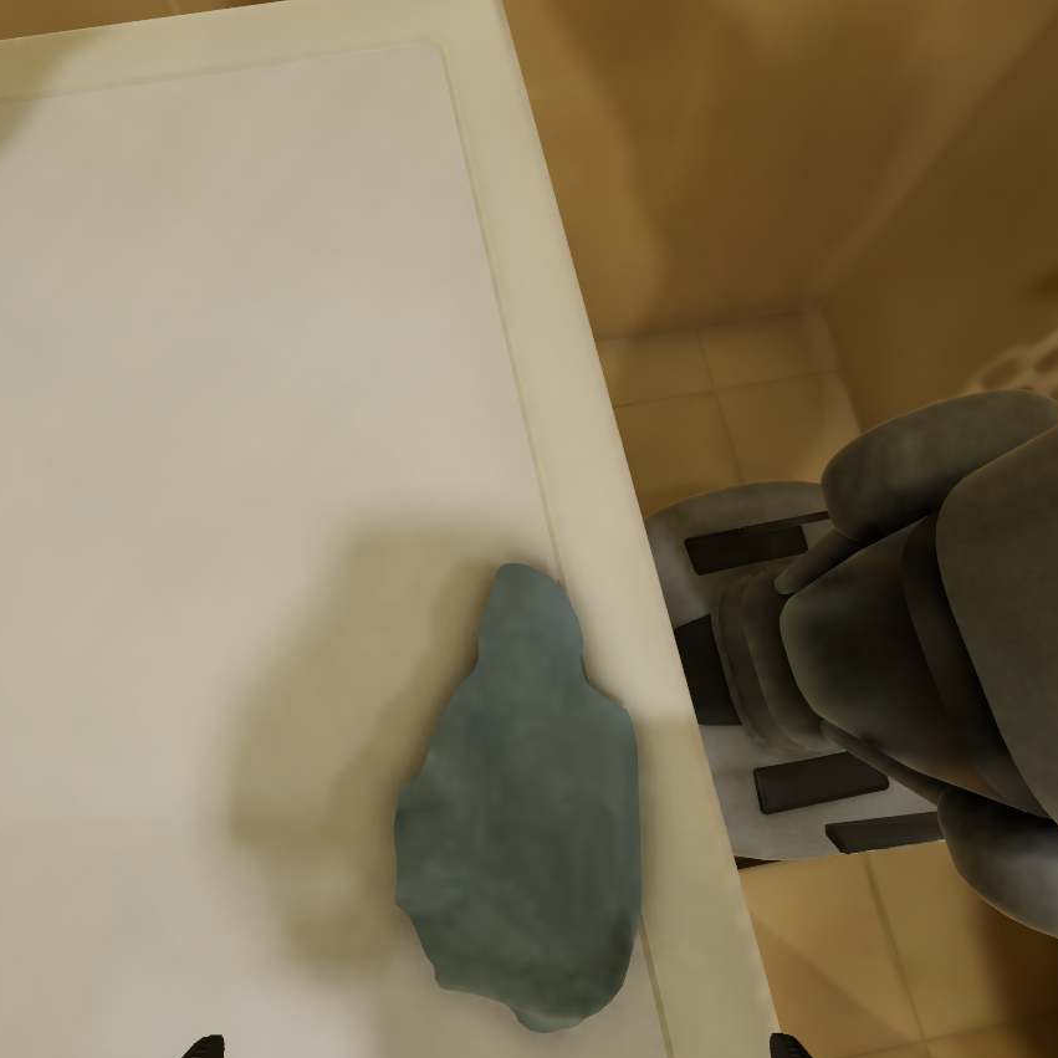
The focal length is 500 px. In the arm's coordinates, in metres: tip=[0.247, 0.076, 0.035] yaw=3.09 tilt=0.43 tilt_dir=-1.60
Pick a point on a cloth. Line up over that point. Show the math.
Cloth: at (552, 770)
Where the gripper would land: (499, 961)
Gap right in the picture ≈ 0.014 m
Gap up in the picture ≈ 0.035 m
Picture right, in the arm's axes = (cos(yaw), sin(yaw)) = (cos(3.09), sin(3.09)) = (-0.999, 0.052)
Picture up, in the arm's axes = (-sin(yaw), cos(yaw)) = (-0.052, -0.999)
Move = gap right × picture right + gap up × picture up = 0.014 × (-0.999, 0.052) + 0.035 × (-0.052, -0.999) = (-0.016, -0.034) m
Goal = tip + move = (0.247, 0.076) + (-0.016, -0.034) = (0.231, 0.042) m
Distance to move = √((-0.016)² + (-0.034)²) = 0.038 m
Lined up already (within 0.02 m)? 0.038 ≥ 0.02, so no
